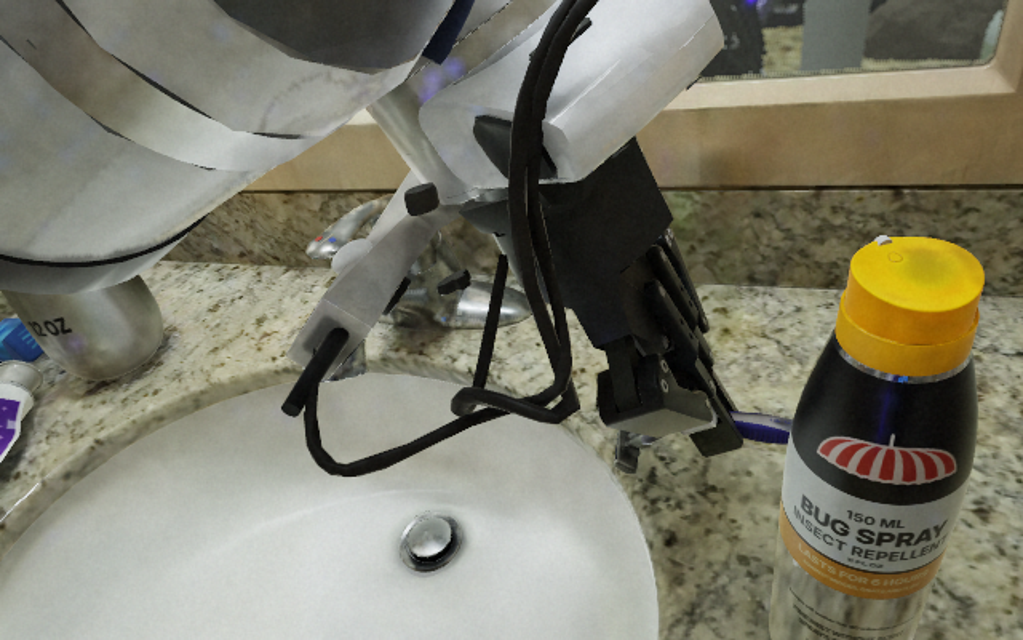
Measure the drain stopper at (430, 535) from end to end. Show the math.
Physical size ≈ 3.5 cm
Endpoints: (413, 553), (445, 521)
Apparent size = √((445 − 413)² + (553 − 521)²) = 45 px
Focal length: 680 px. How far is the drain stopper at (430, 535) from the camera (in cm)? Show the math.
Distance = focal length × physical size / apparent size = 680 × 3.5 / 45 = 52.9 cm
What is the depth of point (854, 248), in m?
0.45
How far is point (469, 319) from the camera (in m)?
0.51
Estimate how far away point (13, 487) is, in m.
0.47
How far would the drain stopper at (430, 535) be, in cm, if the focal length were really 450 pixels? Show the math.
Distance = focal length × physical size / apparent size = 450 × 3.5 / 45 = 35.0 cm
